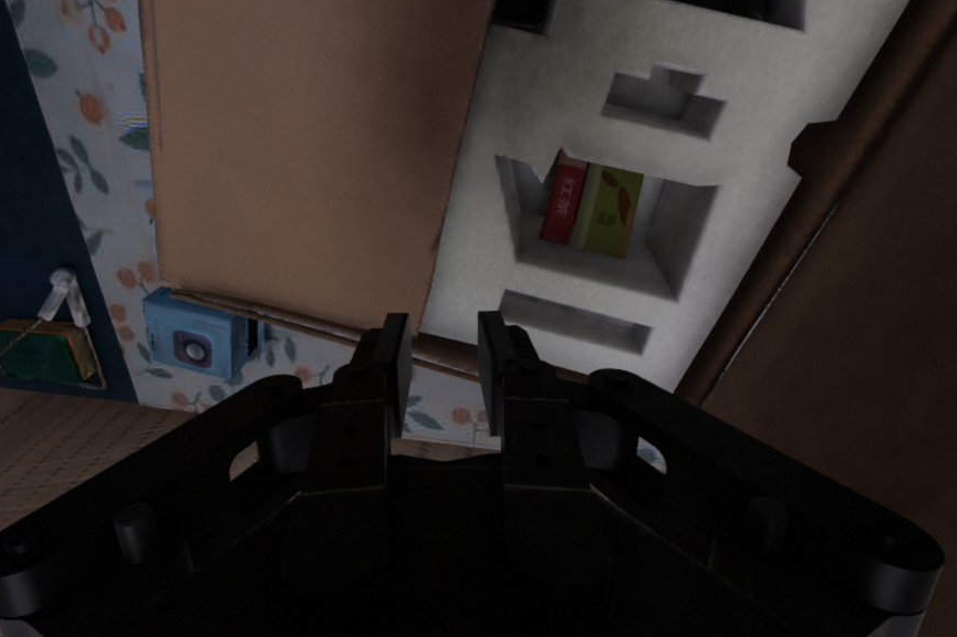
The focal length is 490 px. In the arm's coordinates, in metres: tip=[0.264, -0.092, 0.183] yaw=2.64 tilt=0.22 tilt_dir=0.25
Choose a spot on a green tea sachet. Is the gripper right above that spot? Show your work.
Green tea sachet: pixel (592, 223)
Spot straight below the gripper: (479, 219)
Offset right in the picture ≈ 0.064 m
Offset up in the picture ≈ -0.019 m
Picture right, in the arm's axes = (cos(yaw), sin(yaw)) = (cos(2.64), sin(2.64)) = (-0.877, 0.481)
Picture up, in the arm's axes = (-sin(yaw), cos(yaw)) = (-0.481, -0.877)
Move = offset right · picture right + offset up · picture up = 0.064 · (-0.877, 0.481) + (-0.019) · (-0.481, -0.877) = (-0.047, 0.047) m
New position = tip + move = (0.264, -0.092) + (-0.047, 0.047) = (0.217, -0.045) m
Distance to move = √((-0.047)² + 0.047²) = 0.066 m
Lined up (within 0.02 m)? 0.066 ≥ 0.02, so no
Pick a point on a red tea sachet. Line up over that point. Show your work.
Red tea sachet: pixel (552, 219)
Spot straight below the gripper: (479, 219)
Offset right in the picture ≈ 0.040 m
Offset up in the picture ≈ -0.015 m
Picture right, in the arm's axes = (cos(yaw), sin(yaw)) = (cos(2.64), sin(2.64)) = (-0.877, 0.481)
Picture up, in the arm's axes = (-sin(yaw), cos(yaw)) = (-0.481, -0.877)
Move = offset right · picture right + offset up · picture up = 0.040 · (-0.877, 0.481) + (-0.015) · (-0.481, -0.877) = (-0.028, 0.032) m
New position = tip + move = (0.264, -0.092) + (-0.028, 0.032) = (0.236, -0.060) m
Distance to move = √((-0.028)² + 0.032²) = 0.043 m
Lined up before moving (within 0.02 m)? 0.043 ≥ 0.02, so no
